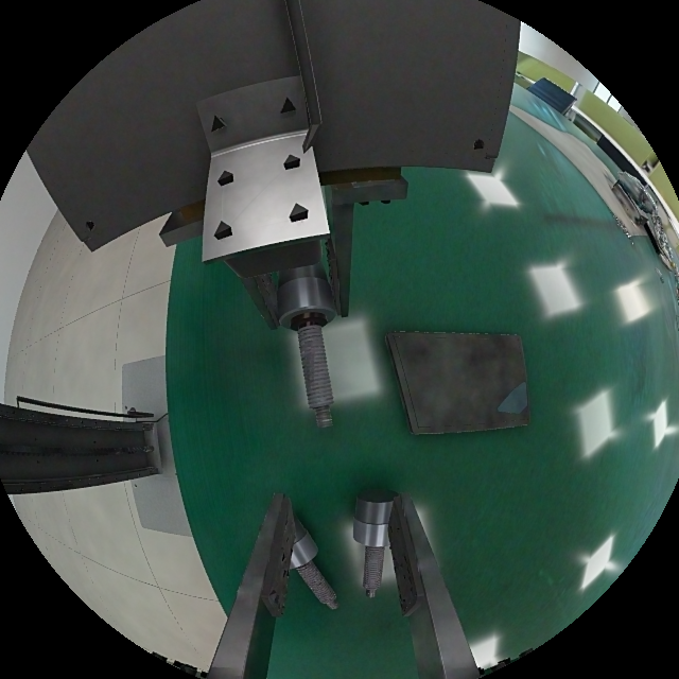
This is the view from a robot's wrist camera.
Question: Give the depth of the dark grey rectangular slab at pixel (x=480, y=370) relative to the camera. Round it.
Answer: 7 inches.

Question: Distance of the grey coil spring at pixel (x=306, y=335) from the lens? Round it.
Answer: 5 inches.

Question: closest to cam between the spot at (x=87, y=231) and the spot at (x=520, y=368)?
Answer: The spot at (x=87, y=231).

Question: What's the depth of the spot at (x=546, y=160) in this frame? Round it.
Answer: 12 inches.

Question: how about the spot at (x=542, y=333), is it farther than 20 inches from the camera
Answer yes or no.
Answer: No.

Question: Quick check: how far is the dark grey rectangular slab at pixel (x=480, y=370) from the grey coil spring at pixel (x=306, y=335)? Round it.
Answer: 5 inches.

